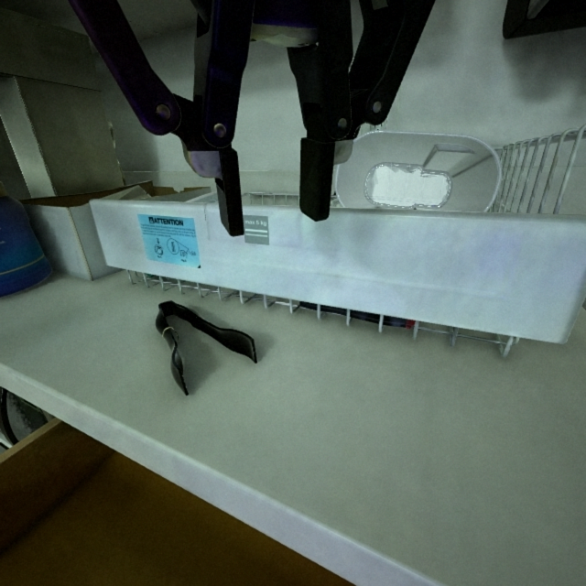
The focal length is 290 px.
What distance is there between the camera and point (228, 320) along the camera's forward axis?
0.350 meters

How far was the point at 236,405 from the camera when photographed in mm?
229

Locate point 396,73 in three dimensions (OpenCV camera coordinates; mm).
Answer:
(45, -94, 125)

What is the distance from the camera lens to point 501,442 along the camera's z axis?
0.193 meters

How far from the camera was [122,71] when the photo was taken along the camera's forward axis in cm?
8.8

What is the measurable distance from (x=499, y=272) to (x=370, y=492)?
7.42 inches

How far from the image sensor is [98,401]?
0.775 feet

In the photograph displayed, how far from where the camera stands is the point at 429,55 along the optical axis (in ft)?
1.770

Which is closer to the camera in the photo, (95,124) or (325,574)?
(325,574)

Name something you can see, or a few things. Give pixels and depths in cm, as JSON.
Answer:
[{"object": "dish rack", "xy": [476, 261], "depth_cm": 23.5}]

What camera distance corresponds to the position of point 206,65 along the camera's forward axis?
0.098 m

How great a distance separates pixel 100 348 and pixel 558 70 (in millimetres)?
786

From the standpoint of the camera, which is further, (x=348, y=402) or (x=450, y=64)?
(x=450, y=64)

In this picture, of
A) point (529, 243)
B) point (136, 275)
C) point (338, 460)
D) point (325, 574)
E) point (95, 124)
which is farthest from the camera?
point (95, 124)

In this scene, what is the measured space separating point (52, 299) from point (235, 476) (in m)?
0.405

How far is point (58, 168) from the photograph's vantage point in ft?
2.125

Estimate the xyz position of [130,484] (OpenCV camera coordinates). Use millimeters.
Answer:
(-189, 223, 338)

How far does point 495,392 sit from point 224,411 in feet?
0.709
